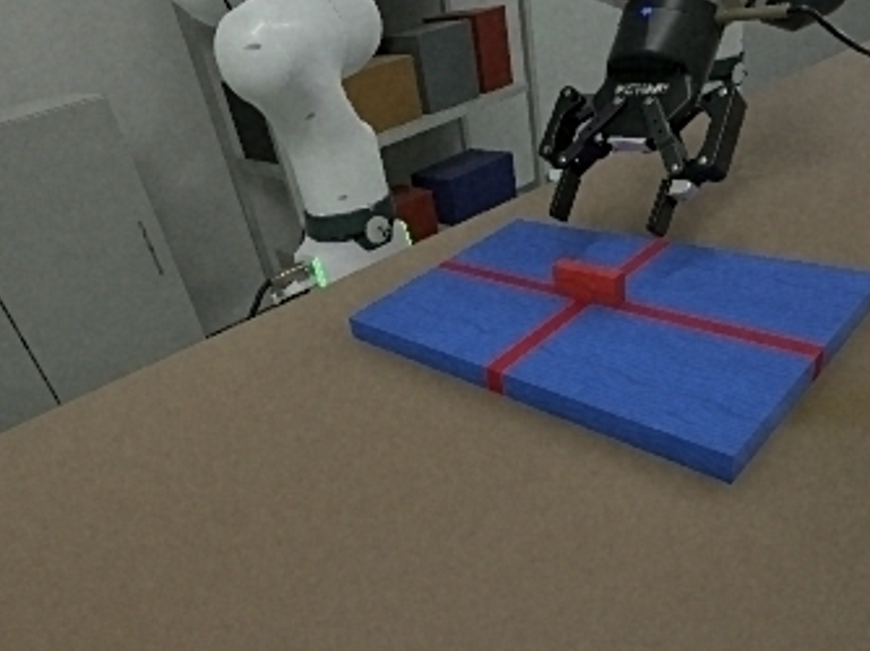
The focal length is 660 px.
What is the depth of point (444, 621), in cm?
31.8
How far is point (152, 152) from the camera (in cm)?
202.2
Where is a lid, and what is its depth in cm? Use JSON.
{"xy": [652, 371], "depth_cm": 42.1}
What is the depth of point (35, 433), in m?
0.55
